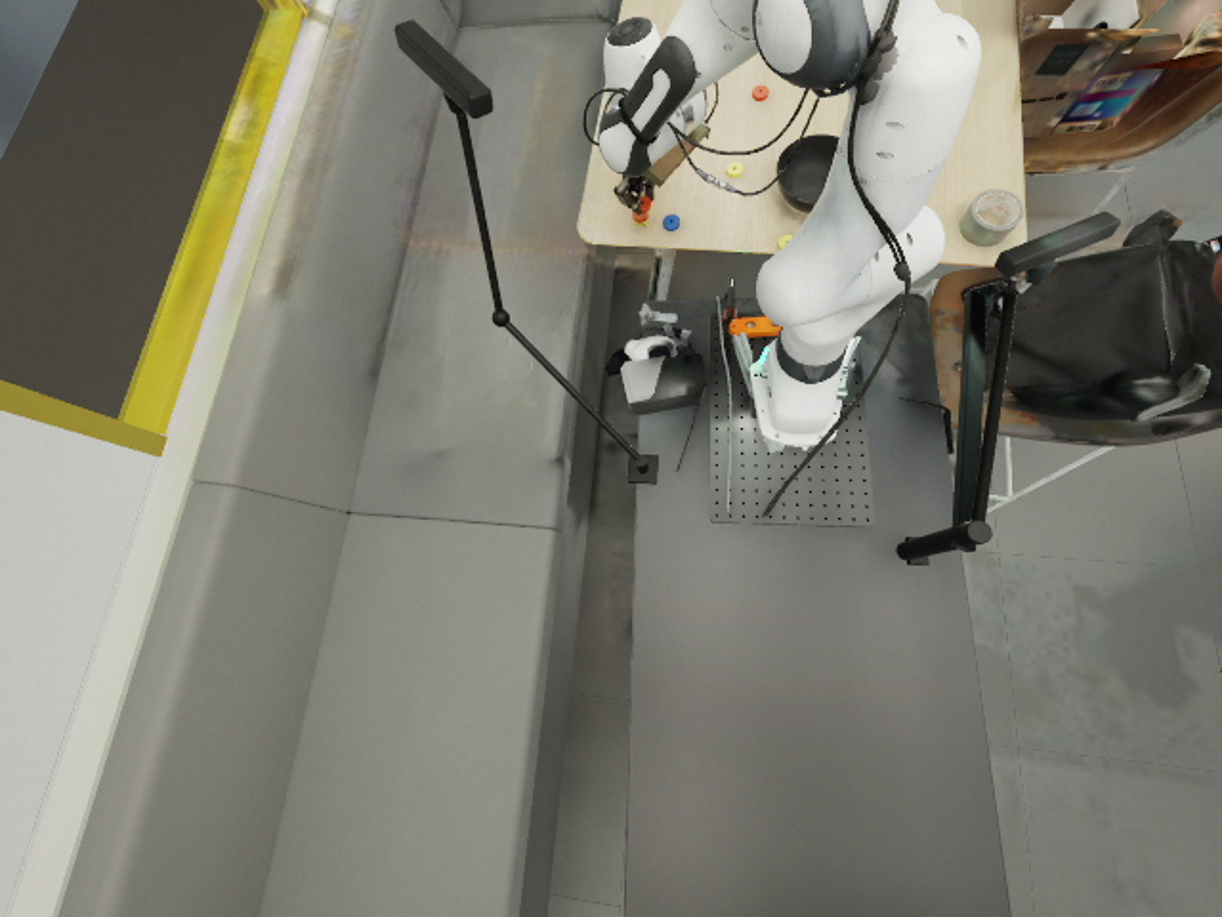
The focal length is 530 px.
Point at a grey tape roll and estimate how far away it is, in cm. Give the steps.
Position in the image: (995, 235)
Edge pixels: (970, 202), (1011, 232)
Size in the image = √((1011 − 970)² + (232 − 202)²) = 51 px
Real size ≈ 9.4 cm
Distance from the camera = focal length × real size ÷ size in the image = 530 × 9.4 ÷ 51 = 97.7 cm
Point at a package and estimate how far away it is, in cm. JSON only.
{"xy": [1117, 81], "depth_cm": 124.3}
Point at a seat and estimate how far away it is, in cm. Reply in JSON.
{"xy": [1062, 428], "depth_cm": 118.0}
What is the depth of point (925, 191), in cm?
57.1
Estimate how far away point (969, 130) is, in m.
1.129
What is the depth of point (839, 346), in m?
0.853
